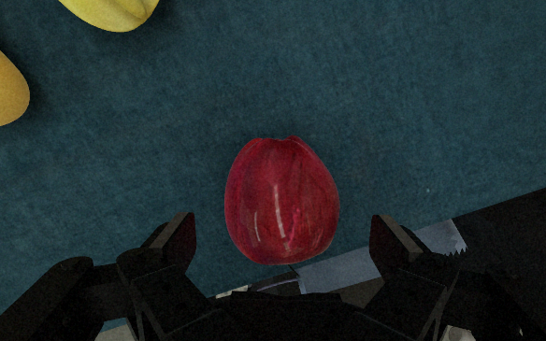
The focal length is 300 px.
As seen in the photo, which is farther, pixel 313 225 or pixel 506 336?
pixel 313 225

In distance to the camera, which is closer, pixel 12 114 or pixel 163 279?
pixel 163 279

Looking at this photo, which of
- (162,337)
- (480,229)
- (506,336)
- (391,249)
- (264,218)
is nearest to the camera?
(162,337)

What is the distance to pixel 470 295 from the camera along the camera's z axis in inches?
3.58

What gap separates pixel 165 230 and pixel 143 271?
3.1 cm

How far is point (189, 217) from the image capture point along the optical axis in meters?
0.134

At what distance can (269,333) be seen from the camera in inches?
2.69

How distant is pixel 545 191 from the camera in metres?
0.463

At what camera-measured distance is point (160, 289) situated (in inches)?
2.92

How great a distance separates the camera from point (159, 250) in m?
0.106

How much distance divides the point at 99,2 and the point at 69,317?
16.9 cm

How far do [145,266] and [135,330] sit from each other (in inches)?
0.81

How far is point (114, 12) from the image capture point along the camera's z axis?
175mm

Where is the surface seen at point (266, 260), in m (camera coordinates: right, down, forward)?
(-0.004, 0.054, 0.176)

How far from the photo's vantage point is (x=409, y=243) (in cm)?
11.1

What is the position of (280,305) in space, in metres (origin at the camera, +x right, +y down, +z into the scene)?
(0.002, 0.036, 0.078)

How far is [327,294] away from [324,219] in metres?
0.099
